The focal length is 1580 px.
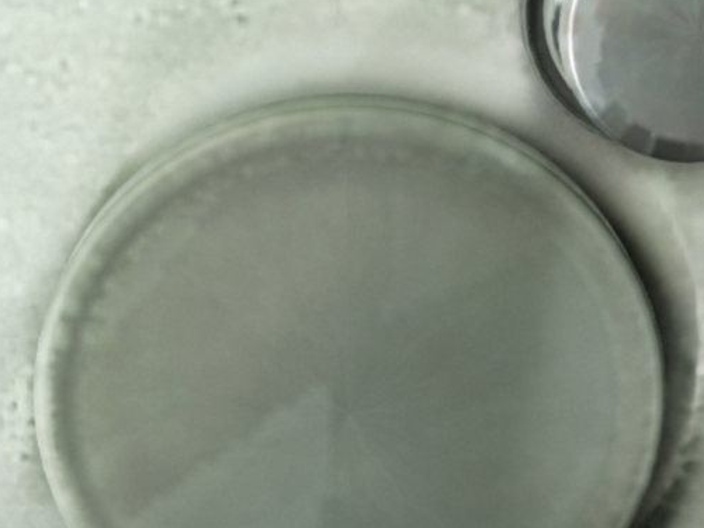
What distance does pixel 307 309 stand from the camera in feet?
0.36

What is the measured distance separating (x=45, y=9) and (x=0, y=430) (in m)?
0.03

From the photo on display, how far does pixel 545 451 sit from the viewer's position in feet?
0.38

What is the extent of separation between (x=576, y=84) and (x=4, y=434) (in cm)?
5.1

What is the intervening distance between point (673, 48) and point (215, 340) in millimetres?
37

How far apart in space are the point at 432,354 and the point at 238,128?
0.070ft

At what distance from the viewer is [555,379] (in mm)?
113

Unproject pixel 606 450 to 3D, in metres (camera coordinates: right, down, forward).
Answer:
(0.019, 0.014, 0.115)

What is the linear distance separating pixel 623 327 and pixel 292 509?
0.091 ft

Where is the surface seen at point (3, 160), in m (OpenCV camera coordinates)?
(-0.025, -0.007, 0.112)

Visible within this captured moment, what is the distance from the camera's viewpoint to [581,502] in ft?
0.38

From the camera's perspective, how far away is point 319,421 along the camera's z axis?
0.374ft

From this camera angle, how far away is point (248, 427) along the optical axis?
4.49 inches

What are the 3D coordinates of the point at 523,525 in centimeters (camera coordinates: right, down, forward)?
(1.3, 2.0, 11.7)

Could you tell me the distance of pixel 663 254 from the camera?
0.12 m

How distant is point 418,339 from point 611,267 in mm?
14

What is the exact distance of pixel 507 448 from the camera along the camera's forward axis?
4.53 inches

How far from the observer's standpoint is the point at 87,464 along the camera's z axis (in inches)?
4.52
